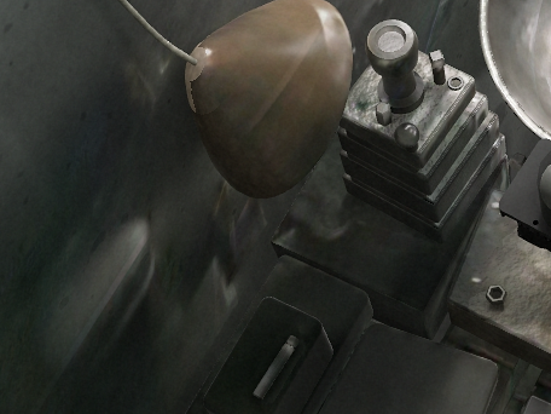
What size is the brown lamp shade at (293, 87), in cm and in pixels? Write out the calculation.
True span: about 12.4 cm
Edges: (199, 135), (352, 58)
Span in pixels = sqrt((352 - 199)^2 + (135 - 58)^2) = 171 px
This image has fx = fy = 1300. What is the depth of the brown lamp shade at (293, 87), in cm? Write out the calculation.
Distance = focal length * true span / span in pixels = 1300 * 12.4 / 171 = 94.3 cm
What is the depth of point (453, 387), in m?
1.03
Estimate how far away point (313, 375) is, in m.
1.01
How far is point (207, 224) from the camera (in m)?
1.09
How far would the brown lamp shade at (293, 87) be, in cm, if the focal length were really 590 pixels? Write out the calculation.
Distance = focal length * true span / span in pixels = 590 * 12.4 / 171 = 42.8 cm
